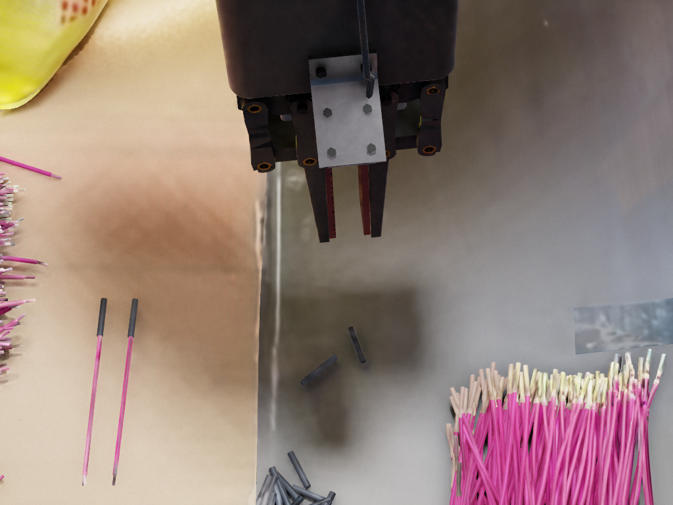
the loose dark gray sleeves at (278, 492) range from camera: 1.23 m
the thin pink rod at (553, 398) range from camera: 1.23 m
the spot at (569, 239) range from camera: 1.30 m
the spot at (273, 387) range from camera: 1.26 m
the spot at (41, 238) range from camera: 1.29 m
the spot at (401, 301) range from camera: 1.28 m
